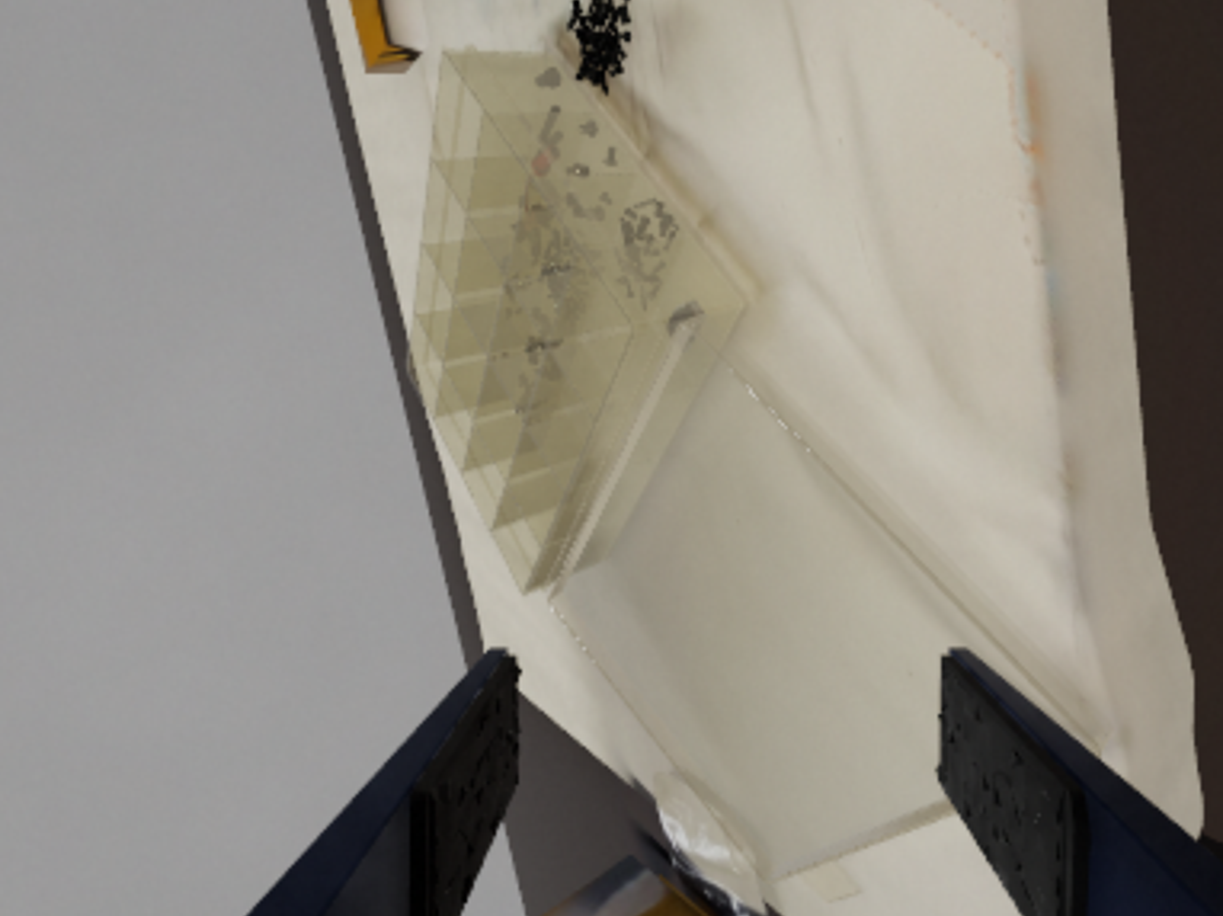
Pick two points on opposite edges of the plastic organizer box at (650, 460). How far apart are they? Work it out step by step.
Actual size ≈ 39.9 cm
Opposite edges: (425, 187), (950, 822)
Apparent size = √((950 − 425)² + (822 − 187)²) = 824 px
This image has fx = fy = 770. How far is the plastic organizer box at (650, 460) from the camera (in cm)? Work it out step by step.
Distance from the camera = focal length × actual size / apparent size = 770 × 39.9 / 824 = 37.3 cm
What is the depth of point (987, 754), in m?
0.122
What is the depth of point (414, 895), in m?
0.095
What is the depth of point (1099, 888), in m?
0.093
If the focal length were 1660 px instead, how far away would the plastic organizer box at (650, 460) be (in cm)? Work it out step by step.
Distance from the camera = focal length × actual size / apparent size = 1660 × 39.9 / 824 = 80.4 cm
